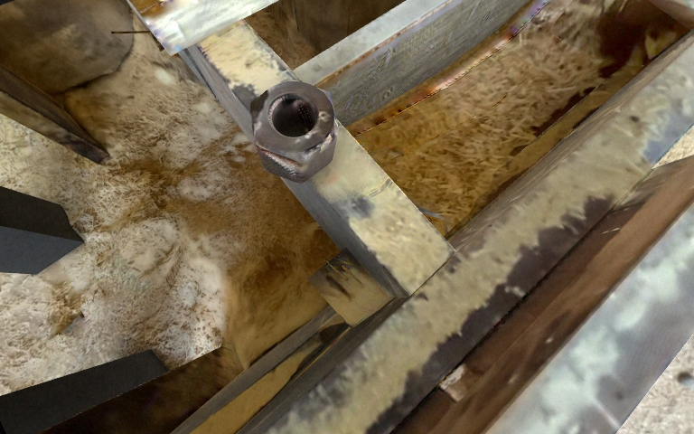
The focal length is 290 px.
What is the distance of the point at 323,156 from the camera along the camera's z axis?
0.15 meters

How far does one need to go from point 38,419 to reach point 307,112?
0.63 metres

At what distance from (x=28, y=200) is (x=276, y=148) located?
3.203 ft

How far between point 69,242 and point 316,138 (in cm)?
97.2

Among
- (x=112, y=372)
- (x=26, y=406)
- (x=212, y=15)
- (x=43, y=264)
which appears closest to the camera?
(x=212, y=15)

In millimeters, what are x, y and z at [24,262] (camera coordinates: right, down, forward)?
(-812, 115, 725)

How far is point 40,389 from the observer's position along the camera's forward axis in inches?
18.17

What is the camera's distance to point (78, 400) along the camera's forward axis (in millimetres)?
500

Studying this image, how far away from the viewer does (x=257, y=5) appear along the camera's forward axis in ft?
0.65

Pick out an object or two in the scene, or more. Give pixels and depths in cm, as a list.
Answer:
- dark nut (300, 157): 13.6 cm

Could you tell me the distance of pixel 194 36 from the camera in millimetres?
187

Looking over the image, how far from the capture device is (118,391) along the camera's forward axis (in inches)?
22.90

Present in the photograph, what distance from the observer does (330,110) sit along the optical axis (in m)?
0.14

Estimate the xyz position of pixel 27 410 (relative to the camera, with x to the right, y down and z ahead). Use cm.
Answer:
(-47.5, 28.7, 42.8)

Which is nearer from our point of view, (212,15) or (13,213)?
(212,15)

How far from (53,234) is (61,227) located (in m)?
0.05

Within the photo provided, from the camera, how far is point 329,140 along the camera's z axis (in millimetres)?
140

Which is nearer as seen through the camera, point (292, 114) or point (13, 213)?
point (292, 114)
